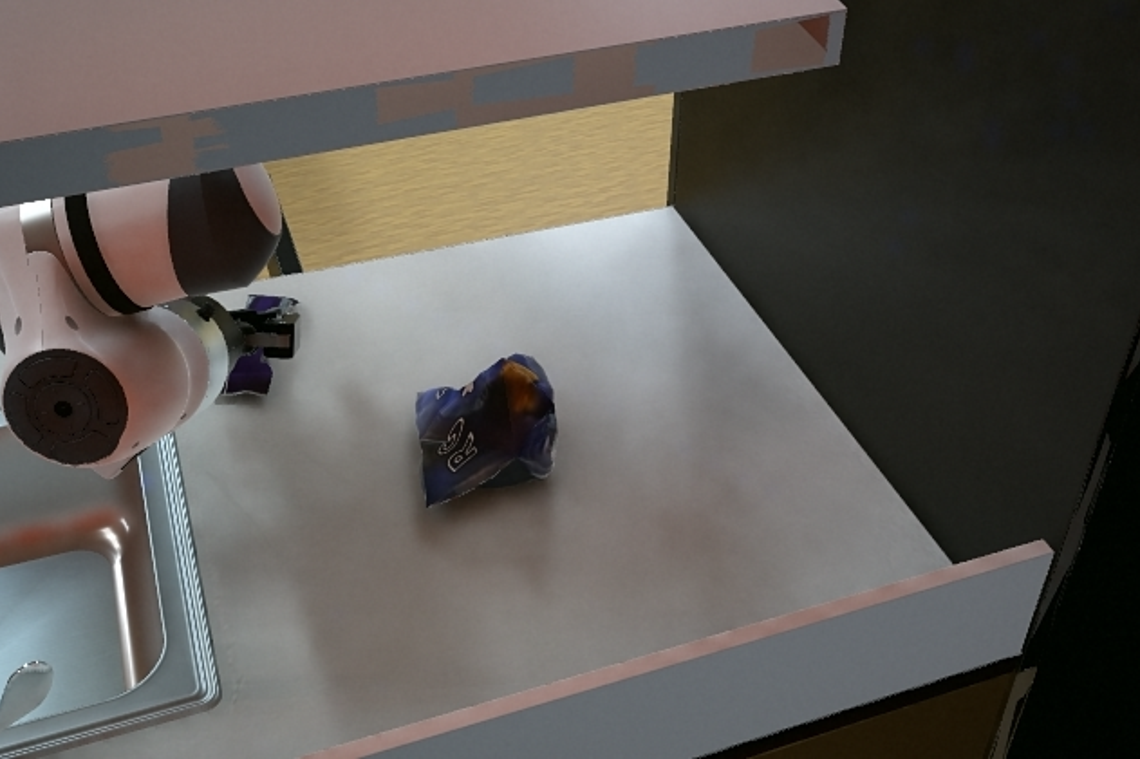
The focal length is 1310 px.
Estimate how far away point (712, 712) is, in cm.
81.1
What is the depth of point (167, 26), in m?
0.511
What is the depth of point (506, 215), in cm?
296.6
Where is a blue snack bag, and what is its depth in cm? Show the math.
Location: (488, 452)
Endpoints: (420, 442), (554, 410)
Size in the image = √((554 − 420)² + (442 − 410)²) = 138 px
Actual size ≈ 10.9 cm
Depth = focal length × actual size ÷ size in the image = 1310 × 10.9 ÷ 138 = 103.5 cm
